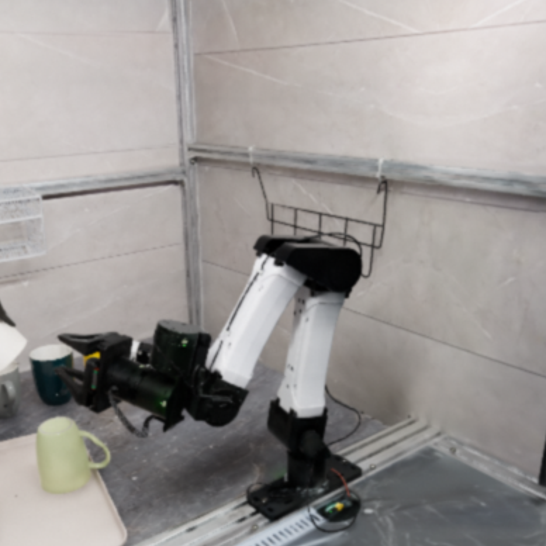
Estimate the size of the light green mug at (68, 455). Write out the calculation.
Actual size ≈ 11.9 cm
Opposite edges: (36, 455), (109, 455)
Apparent size = 109 - 36 = 73 px
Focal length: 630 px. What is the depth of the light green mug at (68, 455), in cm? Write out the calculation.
Distance = focal length · actual size / apparent size = 630 · 11.9 / 73 = 102.7 cm
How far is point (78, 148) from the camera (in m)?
1.455
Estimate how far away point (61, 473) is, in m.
1.012
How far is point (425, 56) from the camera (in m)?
1.031
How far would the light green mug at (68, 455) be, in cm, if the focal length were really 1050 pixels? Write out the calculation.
Distance = focal length · actual size / apparent size = 1050 · 11.9 / 73 = 171.2 cm
